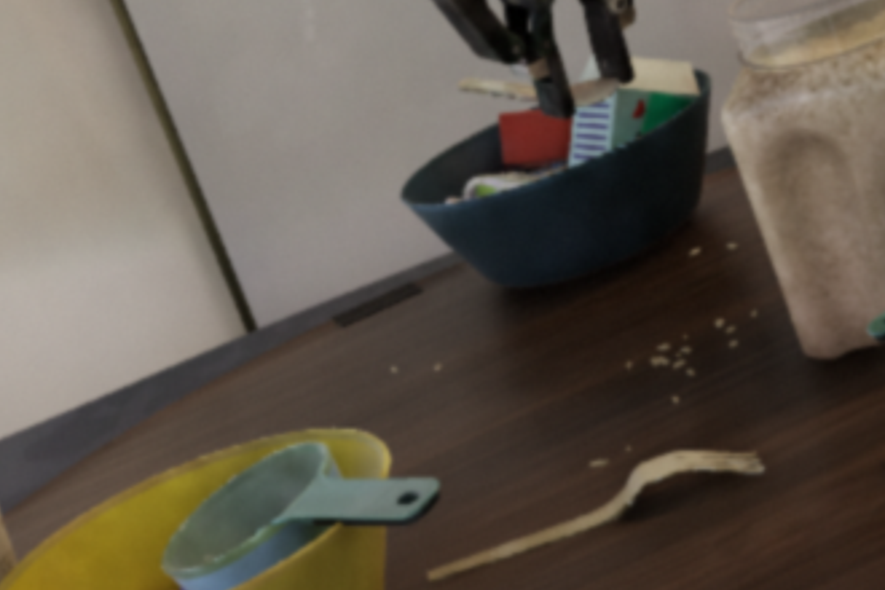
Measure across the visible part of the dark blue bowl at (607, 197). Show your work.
True size ≈ 14.7 cm
Edges: (431, 229), (704, 155)
Size in pixels = √((704 − 431)² + (229 − 155)²) = 283 px
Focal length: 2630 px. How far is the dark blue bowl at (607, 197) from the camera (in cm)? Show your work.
Depth = focal length × true size ÷ size in pixels = 2630 × 14.7 ÷ 283 = 136.6 cm
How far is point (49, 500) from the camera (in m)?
1.40
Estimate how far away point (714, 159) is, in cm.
267.8
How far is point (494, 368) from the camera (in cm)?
130.5
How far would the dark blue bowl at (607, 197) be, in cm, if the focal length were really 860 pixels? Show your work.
Depth = focal length × true size ÷ size in pixels = 860 × 14.7 ÷ 283 = 44.7 cm
